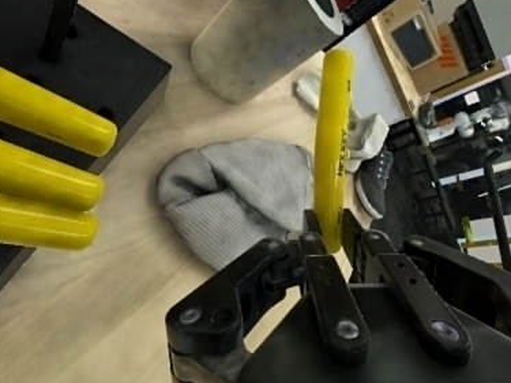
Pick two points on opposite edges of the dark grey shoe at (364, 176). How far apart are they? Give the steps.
Real size ≈ 7.2 cm
Edge pixels: (351, 175), (385, 180)
Size in the image = √((385 - 351)² + (180 - 175)²) = 34 px
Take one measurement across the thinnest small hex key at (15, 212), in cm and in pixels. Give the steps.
Real size ≈ 1.4 cm
Edge pixels: (11, 243), (18, 196)
Size in the image = √((18 - 11)² + (243 - 196)²) = 48 px
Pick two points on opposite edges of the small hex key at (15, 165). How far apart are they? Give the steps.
Real size ≈ 1.4 cm
Edge pixels: (6, 193), (22, 147)
Size in the image = √((22 - 6)² + (193 - 147)²) = 49 px
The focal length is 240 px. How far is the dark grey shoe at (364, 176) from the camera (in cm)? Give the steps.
Depth = focal length · real size / size in the image = 240 · 7.2 / 34 = 50.8 cm
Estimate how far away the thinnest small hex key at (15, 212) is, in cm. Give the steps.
Depth = focal length · real size / size in the image = 240 · 1.4 / 48 = 7.0 cm
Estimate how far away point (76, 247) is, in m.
0.084
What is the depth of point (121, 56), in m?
0.183
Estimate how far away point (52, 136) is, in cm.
8.0
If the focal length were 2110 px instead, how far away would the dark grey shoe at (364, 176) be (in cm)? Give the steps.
Depth = focal length · real size / size in the image = 2110 · 7.2 / 34 = 446.8 cm
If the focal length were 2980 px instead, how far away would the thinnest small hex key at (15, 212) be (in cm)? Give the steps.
Depth = focal length · real size / size in the image = 2980 · 1.4 / 48 = 86.9 cm
